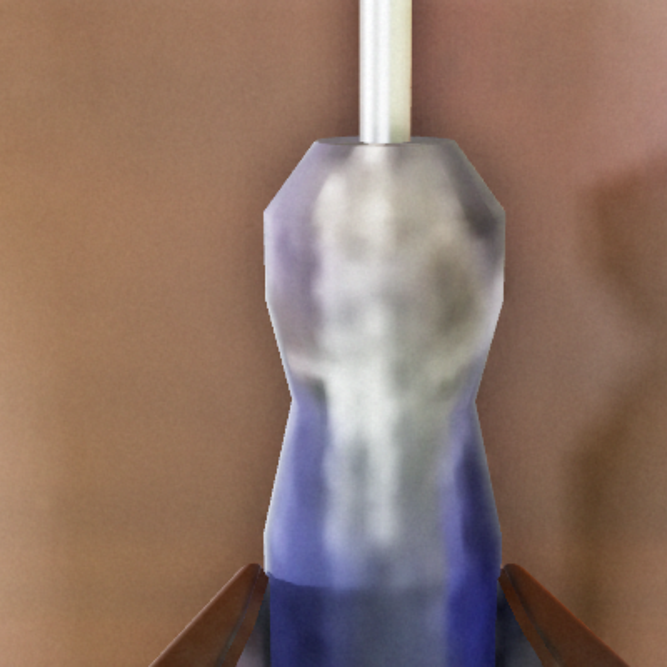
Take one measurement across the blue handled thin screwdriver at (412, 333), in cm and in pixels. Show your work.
Actual size ≈ 1.8 cm
Edge pixels: (275, 333), (493, 333)
Size in pixels = 493 - 275 = 218 px
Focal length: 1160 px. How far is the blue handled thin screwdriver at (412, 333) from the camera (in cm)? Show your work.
Depth = focal length × actual size / size in pixels = 1160 × 1.8 / 218 = 9.6 cm
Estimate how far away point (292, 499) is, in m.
0.101
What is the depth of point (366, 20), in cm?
9.6
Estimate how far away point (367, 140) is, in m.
0.098
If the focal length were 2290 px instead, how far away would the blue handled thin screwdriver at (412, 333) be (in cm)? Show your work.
Depth = focal length × actual size / size in pixels = 2290 × 1.8 / 218 = 18.9 cm
